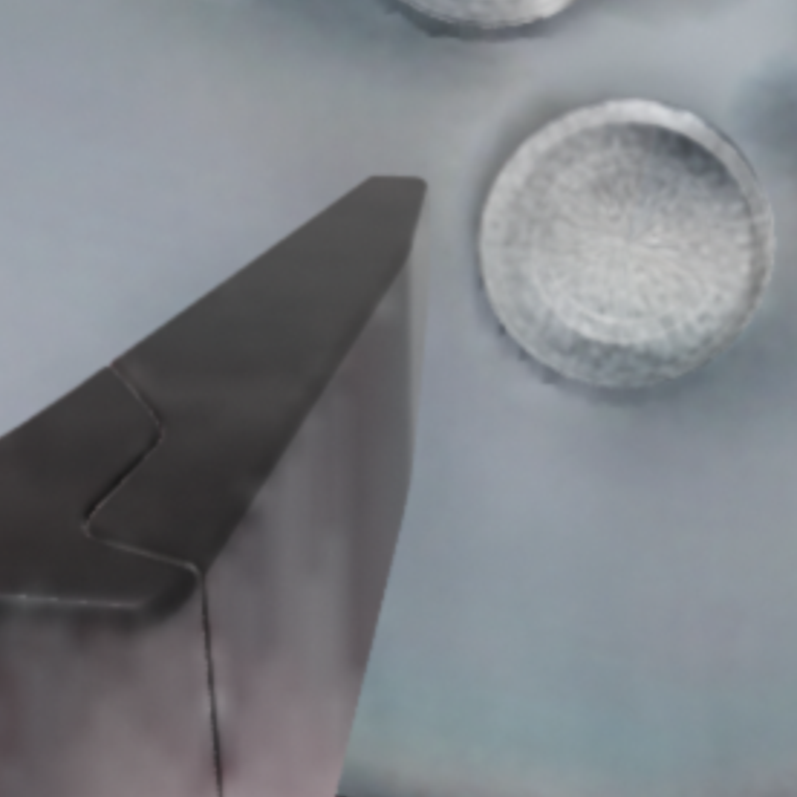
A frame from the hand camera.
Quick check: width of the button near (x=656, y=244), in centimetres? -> 2.5 cm.
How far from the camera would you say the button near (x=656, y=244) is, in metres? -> 0.133 m.
